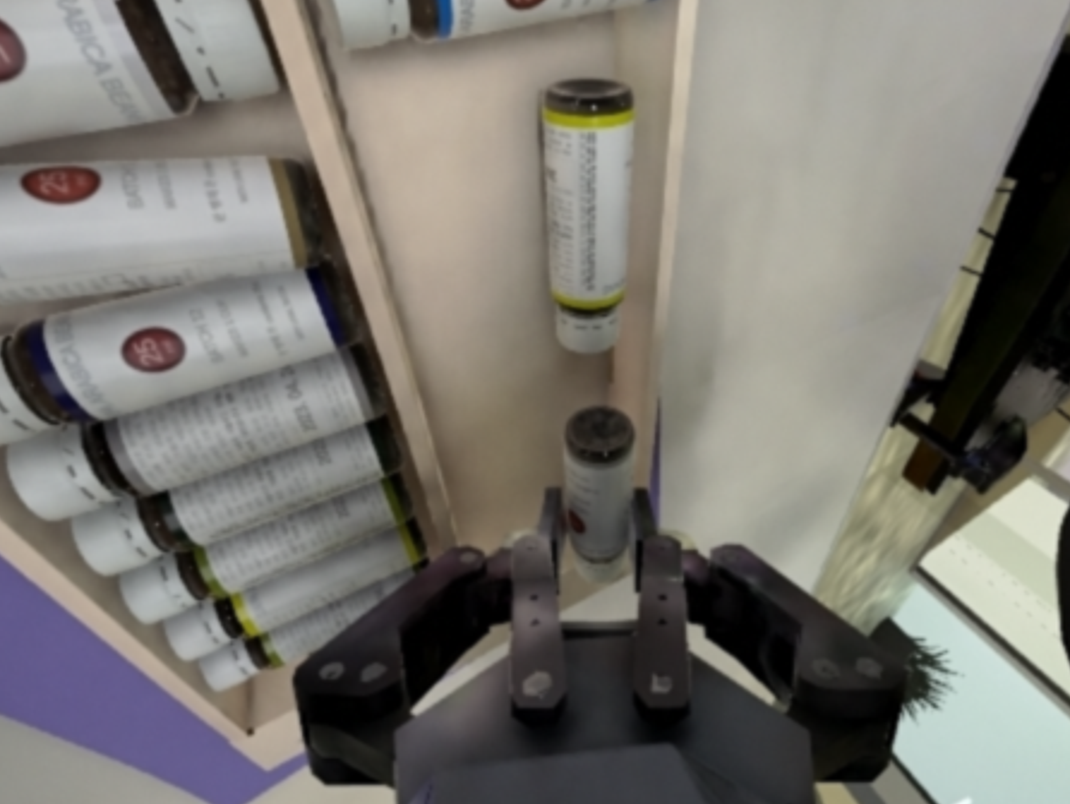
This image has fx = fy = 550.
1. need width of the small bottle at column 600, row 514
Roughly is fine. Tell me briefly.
The estimated width of the small bottle at column 600, row 514 is 0.02 meters.
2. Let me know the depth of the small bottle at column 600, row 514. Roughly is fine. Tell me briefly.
The small bottle at column 600, row 514 sits 0.19 meters from the camera.
